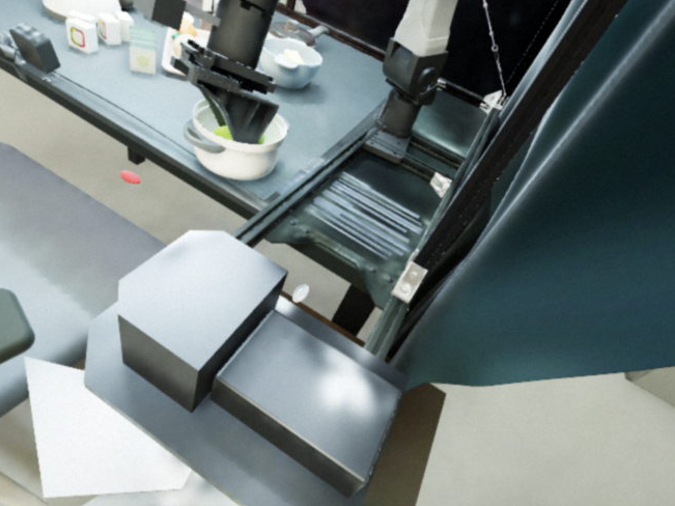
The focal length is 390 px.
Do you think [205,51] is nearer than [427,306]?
Yes

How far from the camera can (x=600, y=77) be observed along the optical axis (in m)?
0.299

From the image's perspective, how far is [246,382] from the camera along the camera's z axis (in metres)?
0.248

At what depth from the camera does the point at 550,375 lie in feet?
0.809

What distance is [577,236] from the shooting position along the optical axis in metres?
0.261

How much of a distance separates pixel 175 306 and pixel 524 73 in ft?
3.282

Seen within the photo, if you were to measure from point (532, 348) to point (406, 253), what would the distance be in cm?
24.4

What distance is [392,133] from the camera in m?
0.688

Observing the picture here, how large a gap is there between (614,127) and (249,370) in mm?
270

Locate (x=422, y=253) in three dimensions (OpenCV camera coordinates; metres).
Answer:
(0.083, 0.001, 0.404)

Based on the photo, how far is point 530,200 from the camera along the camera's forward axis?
305mm

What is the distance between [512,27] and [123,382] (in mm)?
1037

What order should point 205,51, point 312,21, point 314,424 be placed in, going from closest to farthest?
1. point 314,424
2. point 205,51
3. point 312,21

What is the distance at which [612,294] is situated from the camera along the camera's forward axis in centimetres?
23.6

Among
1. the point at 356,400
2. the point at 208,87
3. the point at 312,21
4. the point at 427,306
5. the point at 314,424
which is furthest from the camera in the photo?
the point at 312,21

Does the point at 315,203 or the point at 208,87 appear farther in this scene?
the point at 315,203

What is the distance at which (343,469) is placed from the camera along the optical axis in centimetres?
23.3

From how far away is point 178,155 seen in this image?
1.603ft

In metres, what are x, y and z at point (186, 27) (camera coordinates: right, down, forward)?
(-0.283, -0.414, 0.704)

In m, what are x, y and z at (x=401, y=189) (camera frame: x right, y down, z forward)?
(0.093, -0.096, 0.608)

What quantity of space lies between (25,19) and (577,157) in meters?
0.820

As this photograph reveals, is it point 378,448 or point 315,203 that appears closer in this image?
point 378,448

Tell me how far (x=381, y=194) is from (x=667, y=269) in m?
0.387
